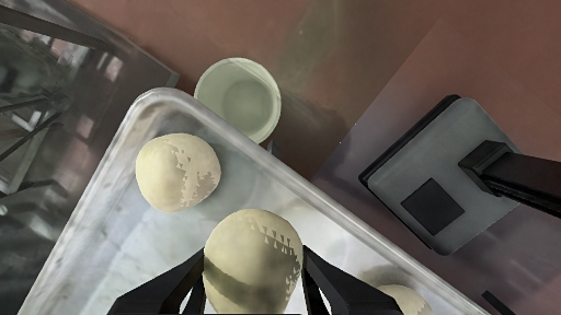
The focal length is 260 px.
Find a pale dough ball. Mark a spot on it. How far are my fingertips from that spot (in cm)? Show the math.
Where the fingertips would meet: pixel (255, 253), depth ≈ 16.9 cm
Pale dough ball: pixel (161, 163), depth ≈ 17.0 cm
Ahead = object depth - fingertip depth = 17.0 - 16.9 = 0.1 cm
Right of the fingertips ≈ -6.1 cm
Down from the fingertips ≈ -5.8 cm
Distance = sqrt(ahead^2 + right^2 + down^2) = sqrt(0.1^2 + (-6.1)^2 + (-5.8)^2) = 8.4 cm
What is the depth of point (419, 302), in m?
0.211
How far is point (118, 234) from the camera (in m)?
0.243
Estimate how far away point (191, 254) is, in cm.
24.4
